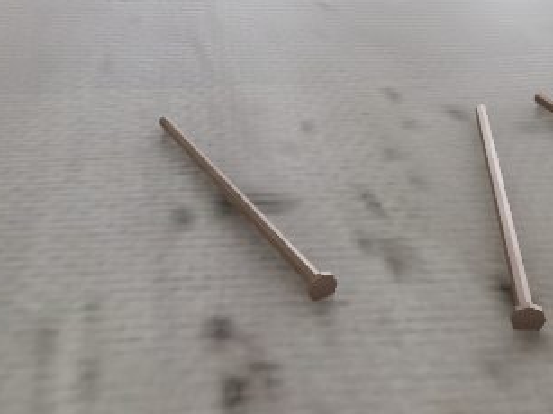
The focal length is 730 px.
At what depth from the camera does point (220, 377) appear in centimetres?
8.7

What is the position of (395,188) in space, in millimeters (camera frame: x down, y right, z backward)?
(-3, 20, -120)

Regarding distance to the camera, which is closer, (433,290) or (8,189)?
(433,290)

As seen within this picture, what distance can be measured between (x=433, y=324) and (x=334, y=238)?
0.02m

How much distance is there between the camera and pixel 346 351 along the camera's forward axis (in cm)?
8.8

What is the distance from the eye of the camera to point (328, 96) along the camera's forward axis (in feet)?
0.51

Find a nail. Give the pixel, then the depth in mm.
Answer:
(525, 317), 88 mm

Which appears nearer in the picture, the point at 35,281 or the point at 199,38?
the point at 35,281

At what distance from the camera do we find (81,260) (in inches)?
4.33

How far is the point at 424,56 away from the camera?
17.1 cm

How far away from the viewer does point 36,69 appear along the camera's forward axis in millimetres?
180

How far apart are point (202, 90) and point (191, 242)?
0.06 metres

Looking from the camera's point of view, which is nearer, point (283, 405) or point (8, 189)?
point (283, 405)

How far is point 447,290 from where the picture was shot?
0.10m

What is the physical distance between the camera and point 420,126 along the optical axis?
13.9 cm

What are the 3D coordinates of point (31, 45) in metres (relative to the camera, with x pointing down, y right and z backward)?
(-0.042, -0.063, -0.195)

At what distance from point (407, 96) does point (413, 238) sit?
0.05 meters

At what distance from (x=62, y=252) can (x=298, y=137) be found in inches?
1.92
